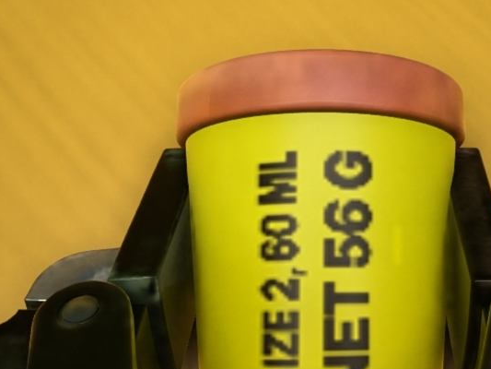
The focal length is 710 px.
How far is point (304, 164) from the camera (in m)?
0.102
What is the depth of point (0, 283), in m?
0.141
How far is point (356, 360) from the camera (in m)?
0.099
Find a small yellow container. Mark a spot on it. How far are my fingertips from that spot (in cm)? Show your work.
Where the fingertips would meet: at (323, 186), depth ≈ 13.6 cm
Small yellow container: at (347, 288), depth ≈ 10.0 cm
Ahead = object depth − fingertip depth = 10.0 − 13.6 = -3.6 cm
Right of the fingertips ≈ 0.5 cm
Down from the fingertips ≈ 1.2 cm
Total distance = √(ahead² + right² + down²) = √((-3.6)² + 0.5² + 1.2²) = 3.8 cm
